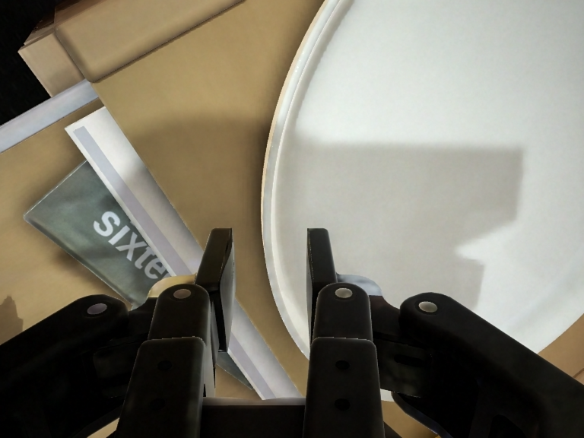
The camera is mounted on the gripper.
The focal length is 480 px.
How far ahead of the fingertips, along the approach axis, is the spot at (52, 299) (inches)?
1.6 inches
Exercise: find the lateral displacement from the fingertips to the spot at (129, 255). (in inches)
Left: 2.6 inches
If you want to line up with the spot at (236, 4), is it a left or a right move?
Left
For alignment with the spot at (52, 299), what lateral step should the arm take (inches)?
Left: 4.0 inches
